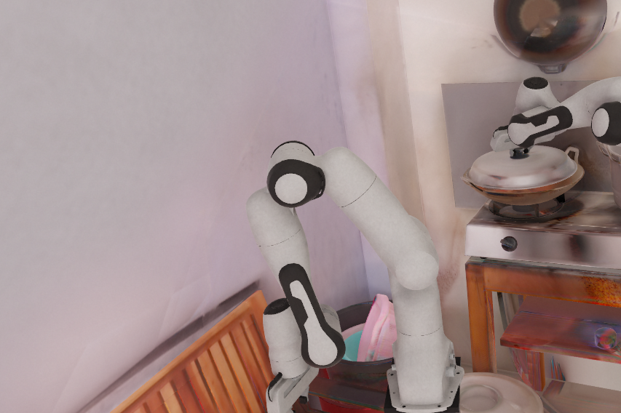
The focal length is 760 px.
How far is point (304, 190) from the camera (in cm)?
156.6
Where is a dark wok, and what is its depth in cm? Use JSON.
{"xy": [563, 24], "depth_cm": 224.7}
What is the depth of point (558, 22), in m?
2.248
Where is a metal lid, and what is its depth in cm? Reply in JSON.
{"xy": [515, 174], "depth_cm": 227.9}
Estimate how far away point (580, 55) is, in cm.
233.8
